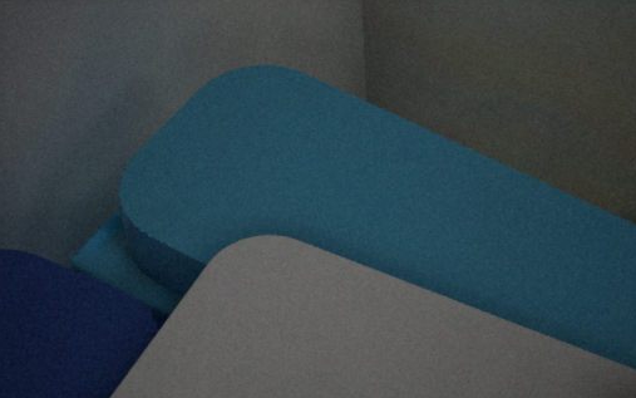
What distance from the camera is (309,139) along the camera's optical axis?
108.6cm

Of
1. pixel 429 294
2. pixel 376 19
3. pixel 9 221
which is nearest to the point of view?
pixel 429 294

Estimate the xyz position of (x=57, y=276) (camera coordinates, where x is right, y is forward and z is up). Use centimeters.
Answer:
(-12.8, 103.4, -3.8)

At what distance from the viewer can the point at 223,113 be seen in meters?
1.102

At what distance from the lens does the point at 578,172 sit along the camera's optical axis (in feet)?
4.906

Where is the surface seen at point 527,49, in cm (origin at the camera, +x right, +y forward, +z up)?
(14.3, 143.3, 10.2)

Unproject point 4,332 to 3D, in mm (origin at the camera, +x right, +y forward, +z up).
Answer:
(-151, 1012, -64)

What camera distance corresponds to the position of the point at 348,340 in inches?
38.11

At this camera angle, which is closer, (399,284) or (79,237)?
(399,284)

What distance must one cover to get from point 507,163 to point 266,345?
23.22 inches

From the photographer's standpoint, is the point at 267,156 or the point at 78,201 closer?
the point at 267,156

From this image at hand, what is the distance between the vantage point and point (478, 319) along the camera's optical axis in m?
0.972

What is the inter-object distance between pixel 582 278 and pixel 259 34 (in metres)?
0.395

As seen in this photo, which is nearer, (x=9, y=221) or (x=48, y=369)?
(x=48, y=369)

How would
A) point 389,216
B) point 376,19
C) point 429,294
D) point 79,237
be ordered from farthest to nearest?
1. point 376,19
2. point 79,237
3. point 389,216
4. point 429,294

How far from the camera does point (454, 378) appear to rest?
0.951m

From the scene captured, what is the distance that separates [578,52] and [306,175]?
15.53 inches

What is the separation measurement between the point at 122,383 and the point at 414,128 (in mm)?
225

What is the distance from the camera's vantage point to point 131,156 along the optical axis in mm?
1240

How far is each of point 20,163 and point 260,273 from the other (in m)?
0.191

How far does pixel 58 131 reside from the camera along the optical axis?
3.774 feet

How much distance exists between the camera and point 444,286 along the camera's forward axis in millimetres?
1017

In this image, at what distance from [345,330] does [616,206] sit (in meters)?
0.568
